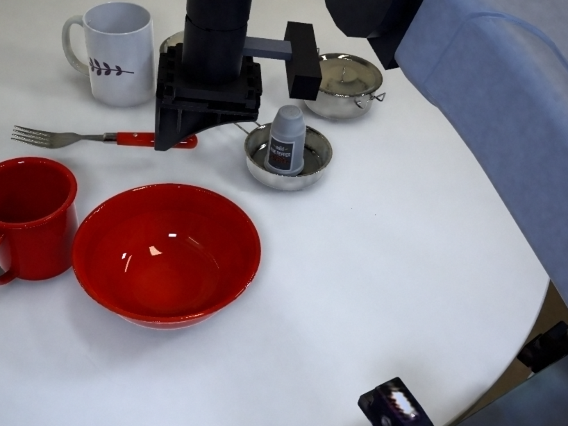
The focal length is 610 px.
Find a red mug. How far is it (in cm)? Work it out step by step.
Pixel: (2, 196)
Edge pixels: (18, 157), (33, 280)
Size in pixels = sqrt((33 - 18)^2 + (280 - 157)^2) = 124 px
Physical size: about 11.4 cm
Distance from the camera = focal length * physical size / size in pixels = 610 * 11.4 / 124 = 56.1 cm
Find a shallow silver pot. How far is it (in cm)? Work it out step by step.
Pixel: (324, 105)
Edge pixels: (306, 104), (372, 105)
Size in pixels = sqrt((372 - 306)^2 + (105 - 104)^2) = 66 px
Physical size: about 8.2 cm
Distance from the camera = focal length * physical size / size in pixels = 610 * 8.2 / 66 = 75.8 cm
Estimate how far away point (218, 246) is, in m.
0.587
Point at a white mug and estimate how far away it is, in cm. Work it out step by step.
Pixel: (107, 55)
Edge pixels: (105, 2), (111, 106)
Size in pixels = sqrt((111 - 105)^2 + (106 - 2)^2) = 104 px
Physical size: about 12.3 cm
Distance from the camera = focal length * physical size / size in pixels = 610 * 12.3 / 104 = 72.1 cm
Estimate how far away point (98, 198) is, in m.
0.650
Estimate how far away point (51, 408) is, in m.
0.487
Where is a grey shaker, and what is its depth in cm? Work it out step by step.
Pixel: (281, 152)
Edge pixels: (269, 136), (304, 143)
Size in pixels = sqrt((304 - 269)^2 + (143 - 136)^2) = 36 px
Physical size: about 4.0 cm
Distance from the camera = focal length * physical size / size in pixels = 610 * 4.0 / 36 = 67.8 cm
